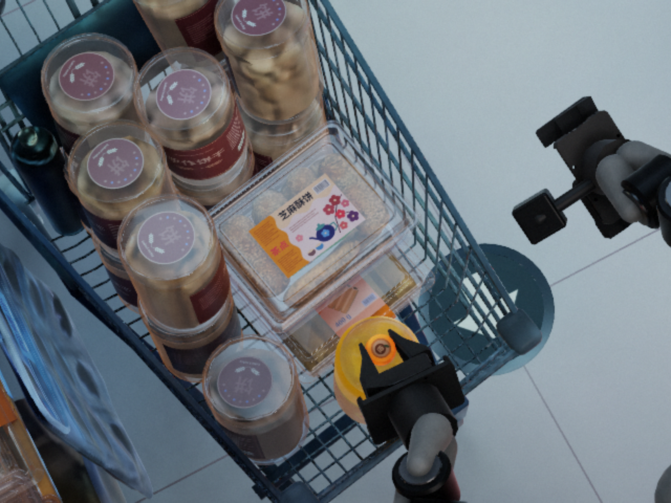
How big is the depth gap between pixel x=240, y=29 and pixel x=615, y=206? Answer: about 0.40m
How far would I have to move to get from pixel x=3, y=312 to pixel x=574, y=109 in a straight line? Answer: about 0.72m
camera to pixel x=116, y=172 distance pls Answer: about 2.24m
So how far away from us is pixel x=280, y=501 in this picture? Answer: about 2.16m
